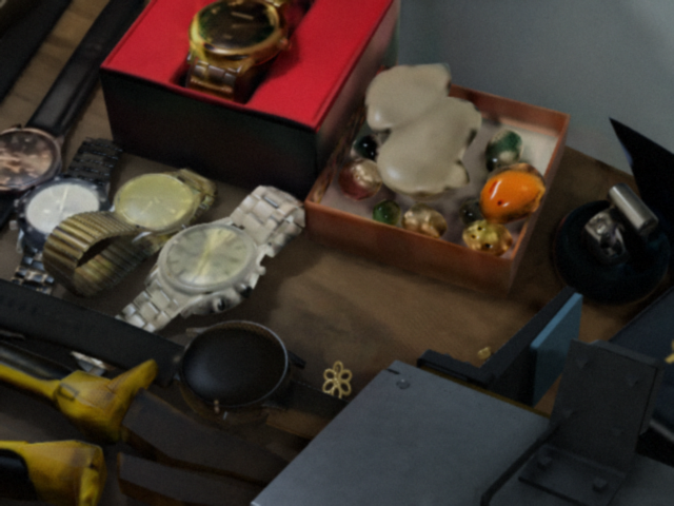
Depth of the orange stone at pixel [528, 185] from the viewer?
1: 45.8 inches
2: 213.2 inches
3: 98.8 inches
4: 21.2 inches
4: 21.2 inches
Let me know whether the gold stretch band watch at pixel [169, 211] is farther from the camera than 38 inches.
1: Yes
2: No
2: No
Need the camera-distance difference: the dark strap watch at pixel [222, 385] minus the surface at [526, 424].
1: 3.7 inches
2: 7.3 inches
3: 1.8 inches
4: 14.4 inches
1: 3.7 inches
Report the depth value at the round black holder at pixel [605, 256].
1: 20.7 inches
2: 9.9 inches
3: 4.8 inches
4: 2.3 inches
1: 20.7 inches
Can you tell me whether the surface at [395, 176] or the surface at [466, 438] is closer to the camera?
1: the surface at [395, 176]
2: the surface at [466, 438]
2: the surface at [466, 438]
